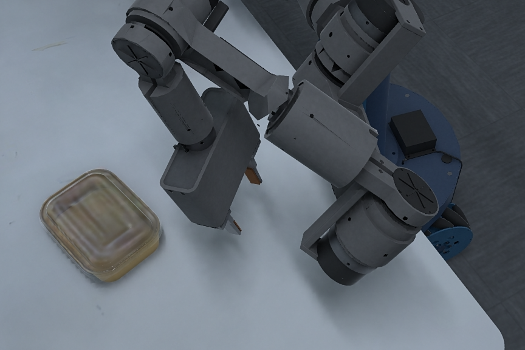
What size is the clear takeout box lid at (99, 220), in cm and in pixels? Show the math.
Physical size ~ 12.5 cm
Opposite edges: (65, 252), (133, 191)
Size in the image = sqrt((133 - 65)**2 + (252 - 191)**2) = 91 px
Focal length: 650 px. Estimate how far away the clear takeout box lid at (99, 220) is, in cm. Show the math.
Distance from the camera = focal length * physical size / size in the image = 650 * 12.5 / 91 = 89.3 cm
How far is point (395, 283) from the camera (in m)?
0.89
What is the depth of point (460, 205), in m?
1.91
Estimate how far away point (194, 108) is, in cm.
66.0
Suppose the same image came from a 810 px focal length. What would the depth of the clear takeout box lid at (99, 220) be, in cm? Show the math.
Distance from the camera = focal length * physical size / size in the image = 810 * 12.5 / 91 = 111.3 cm
